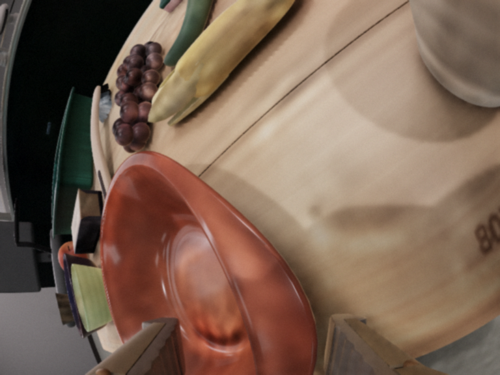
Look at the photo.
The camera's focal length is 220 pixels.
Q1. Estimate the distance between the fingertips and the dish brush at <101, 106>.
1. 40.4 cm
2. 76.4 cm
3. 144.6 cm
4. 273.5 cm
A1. 1

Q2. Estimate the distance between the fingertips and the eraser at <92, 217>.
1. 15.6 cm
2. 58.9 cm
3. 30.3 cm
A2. 3

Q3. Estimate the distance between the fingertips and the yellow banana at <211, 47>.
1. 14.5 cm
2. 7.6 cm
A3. 1

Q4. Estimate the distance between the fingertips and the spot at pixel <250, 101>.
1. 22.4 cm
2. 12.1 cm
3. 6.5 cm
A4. 2

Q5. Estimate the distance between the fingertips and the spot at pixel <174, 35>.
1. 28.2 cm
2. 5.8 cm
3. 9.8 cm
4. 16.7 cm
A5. 1

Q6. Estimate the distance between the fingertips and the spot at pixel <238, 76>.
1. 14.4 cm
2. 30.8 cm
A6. 1

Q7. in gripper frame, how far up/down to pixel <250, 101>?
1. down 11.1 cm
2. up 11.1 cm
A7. 2

